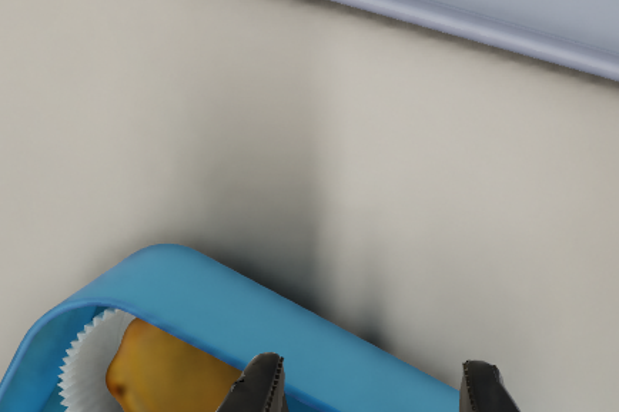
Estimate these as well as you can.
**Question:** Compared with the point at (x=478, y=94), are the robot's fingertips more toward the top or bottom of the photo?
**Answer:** bottom

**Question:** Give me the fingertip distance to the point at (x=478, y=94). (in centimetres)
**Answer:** 12.3

